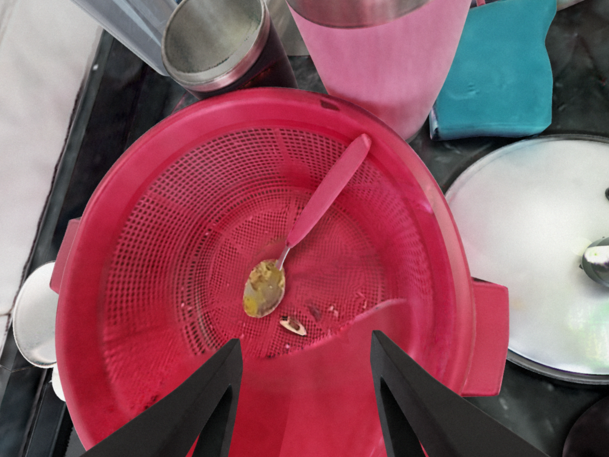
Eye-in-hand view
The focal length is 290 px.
Q: What's the distance from my viewpoint to the red handled spoon at 263,281 (millimetres)?
A: Approx. 263 mm.
Q: Is it the case that the spot at 373,456 lies farther from the camera than the spot at 478,354? Yes or no?
A: Yes.
Q: Less than 600 mm between the lens and the spot at 184,331? Yes or no?
A: Yes.
Q: The spot at 455,341 and the spot at 519,112: how much farther off is the second one (millimetres)?
A: Approx. 80 mm.
Q: Need depth of the spot at 213,196 from the camera. (in millimetres)
A: Approx. 274 mm.
Q: what is distance between the red handled spoon at 263,281 and the spot at 455,341
(in millimetres)
A: Approx. 166 mm.
Q: Camera-to-spot at 322,258 range (millimetres)?
A: Approx. 255 mm.
Q: If you measured straight from the spot at 322,258 to the spot at 478,354 with a ruler, what would you get (millimetres)?
A: Approx. 141 mm.
